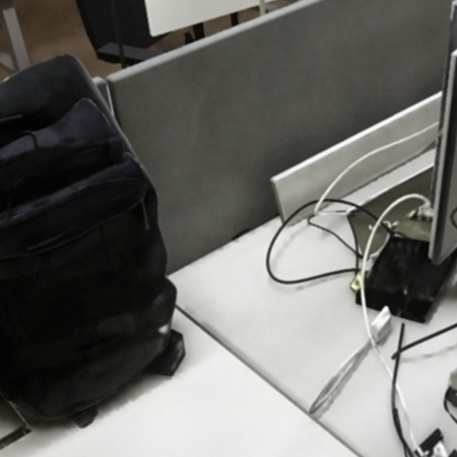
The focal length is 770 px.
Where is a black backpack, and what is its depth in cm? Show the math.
Position in the image: (53, 271)
Edge pixels: (7, 78), (84, 428)
Size in the image = sqrt((84 - 7)^2 + (428 - 78)^2) = 358 px
True size ≈ 53.2 cm
Depth = focal length * true size / size in the image = 770 * 53.2 / 358 = 114.4 cm
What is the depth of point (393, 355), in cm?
127.3
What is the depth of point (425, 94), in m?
1.739
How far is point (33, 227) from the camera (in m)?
1.049
